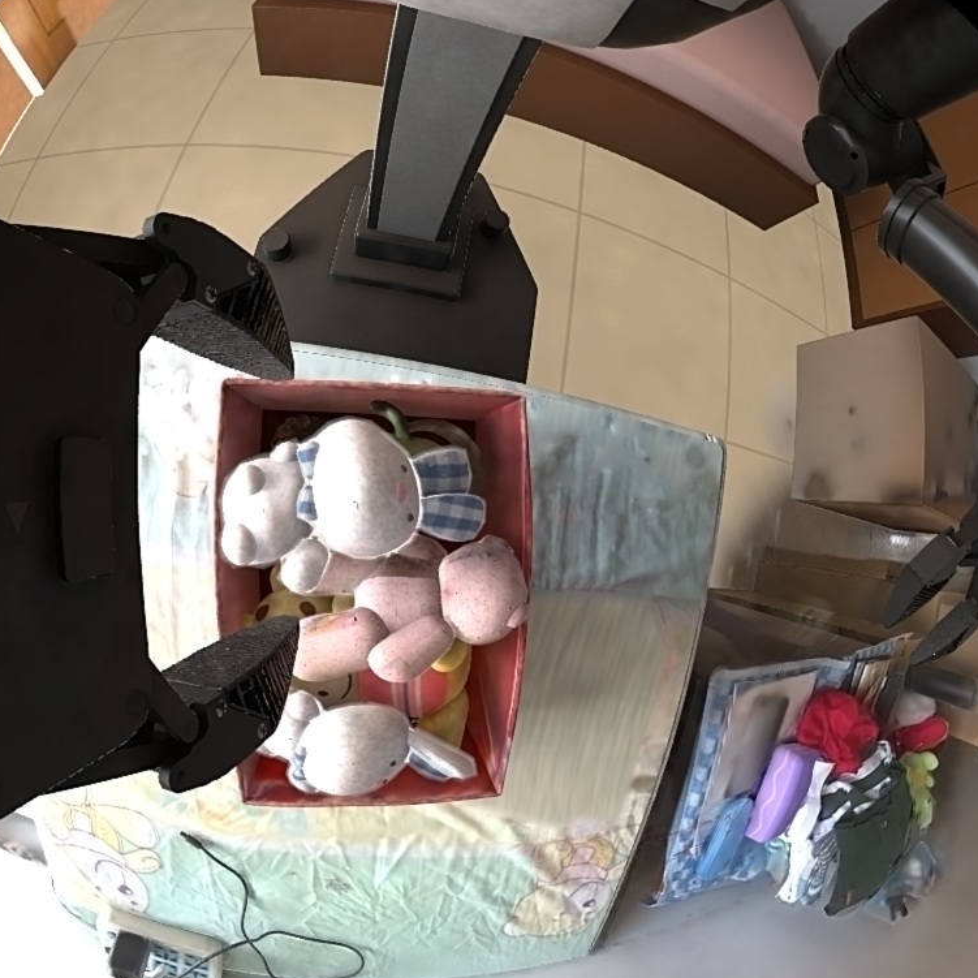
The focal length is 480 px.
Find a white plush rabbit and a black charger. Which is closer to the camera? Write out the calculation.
White plush rabbit: at (357, 474), depth ≈ 21.6 cm
Black charger: at (137, 944), depth ≈ 30.1 cm
Depths: 21.6 < 30.1
Closer to the camera: white plush rabbit
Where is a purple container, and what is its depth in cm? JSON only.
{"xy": [792, 780], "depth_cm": 50.5}
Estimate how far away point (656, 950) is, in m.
0.528
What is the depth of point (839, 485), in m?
1.274
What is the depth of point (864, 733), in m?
0.547
